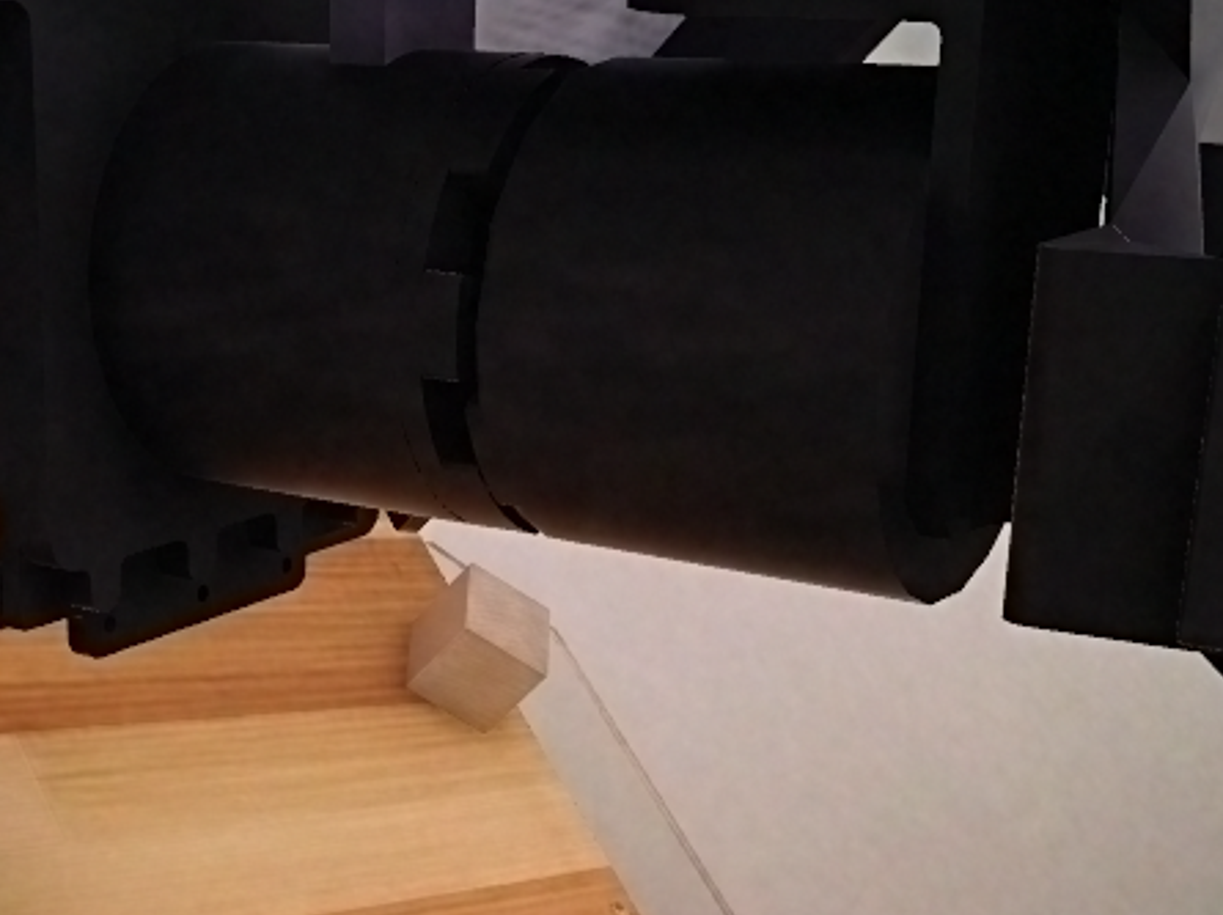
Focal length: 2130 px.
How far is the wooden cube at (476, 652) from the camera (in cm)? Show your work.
True size ≈ 4.0 cm
Edge pixels: (442, 709), (516, 589)
Apparent size = sqrt((516 - 442)^2 + (709 - 589)^2) = 141 px
Depth = focal length * true size / apparent size = 2130 * 4.0 / 141 = 60.4 cm
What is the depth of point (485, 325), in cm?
23.3
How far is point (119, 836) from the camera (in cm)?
50.4
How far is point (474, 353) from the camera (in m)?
0.24
